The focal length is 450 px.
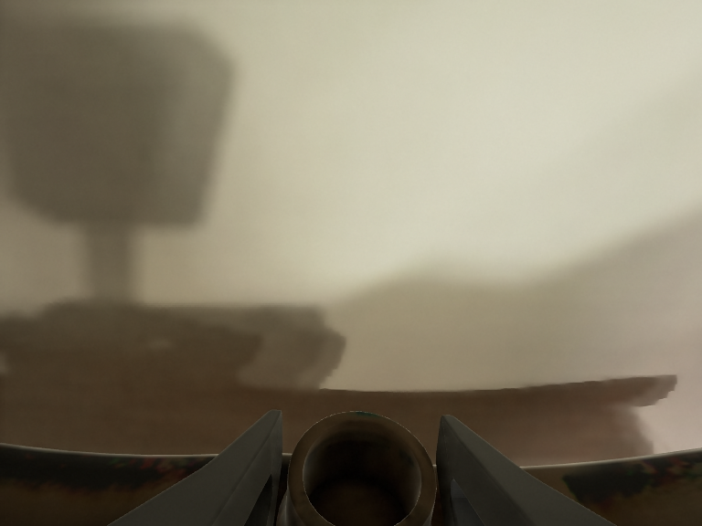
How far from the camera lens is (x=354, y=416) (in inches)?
4.53

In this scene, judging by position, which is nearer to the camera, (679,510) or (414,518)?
(414,518)

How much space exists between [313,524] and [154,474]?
2.26 inches

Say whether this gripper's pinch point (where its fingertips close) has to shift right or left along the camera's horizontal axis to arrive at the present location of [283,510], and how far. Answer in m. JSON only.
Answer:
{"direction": "left", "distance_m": 0.019}

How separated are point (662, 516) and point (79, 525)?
149mm

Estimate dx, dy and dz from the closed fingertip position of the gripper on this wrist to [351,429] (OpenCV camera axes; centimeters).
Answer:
(-0.2, 0.1, 0.5)

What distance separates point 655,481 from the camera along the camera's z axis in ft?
0.42

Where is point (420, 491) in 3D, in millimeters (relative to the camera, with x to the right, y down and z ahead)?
(15, 51, 99)

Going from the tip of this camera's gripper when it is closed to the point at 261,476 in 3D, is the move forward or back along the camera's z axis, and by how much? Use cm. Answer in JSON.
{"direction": "back", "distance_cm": 2.6}

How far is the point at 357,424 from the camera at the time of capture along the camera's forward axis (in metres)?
0.12

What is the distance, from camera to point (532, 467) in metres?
0.14

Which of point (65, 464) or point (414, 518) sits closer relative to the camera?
point (414, 518)

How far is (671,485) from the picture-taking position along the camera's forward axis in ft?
0.41

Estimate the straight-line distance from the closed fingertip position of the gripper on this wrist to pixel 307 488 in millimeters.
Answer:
21

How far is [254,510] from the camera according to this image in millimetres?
93

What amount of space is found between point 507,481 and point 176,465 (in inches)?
3.77

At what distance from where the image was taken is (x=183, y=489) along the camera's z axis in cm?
6.6

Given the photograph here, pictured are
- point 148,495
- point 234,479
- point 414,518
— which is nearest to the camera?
point 234,479

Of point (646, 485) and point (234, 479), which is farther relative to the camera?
point (646, 485)

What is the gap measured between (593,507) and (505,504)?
7.4cm

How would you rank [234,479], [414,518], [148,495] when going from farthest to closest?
[148,495], [414,518], [234,479]

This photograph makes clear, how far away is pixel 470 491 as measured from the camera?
0.08 meters

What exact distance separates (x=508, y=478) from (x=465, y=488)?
0.052 feet

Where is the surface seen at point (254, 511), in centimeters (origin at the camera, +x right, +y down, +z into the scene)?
(-2.0, 5.2, 9.3)

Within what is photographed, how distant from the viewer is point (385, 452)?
4.61 inches

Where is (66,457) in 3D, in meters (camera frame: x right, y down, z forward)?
(-0.082, 0.056, 0.128)

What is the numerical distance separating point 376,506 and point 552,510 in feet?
0.21
